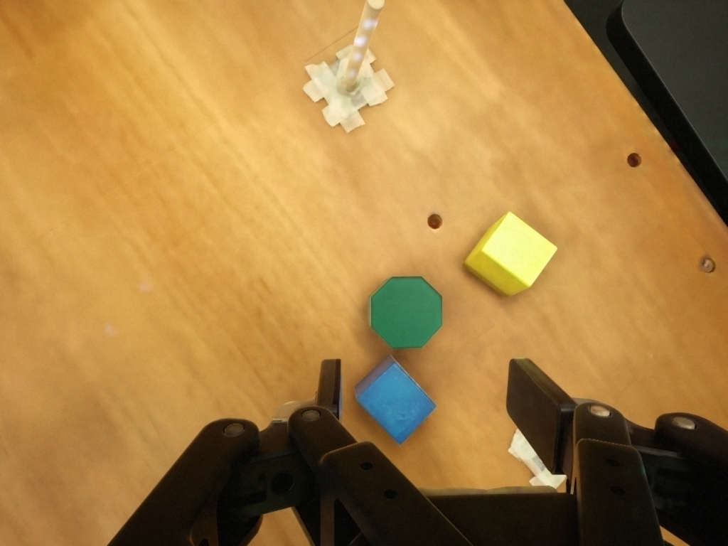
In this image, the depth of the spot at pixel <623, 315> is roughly 276mm.
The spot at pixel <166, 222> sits 267mm from the camera.
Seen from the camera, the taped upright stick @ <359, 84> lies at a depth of 272mm.
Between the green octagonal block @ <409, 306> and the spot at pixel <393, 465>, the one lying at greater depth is the green octagonal block @ <409, 306>.
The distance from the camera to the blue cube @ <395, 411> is 237mm.
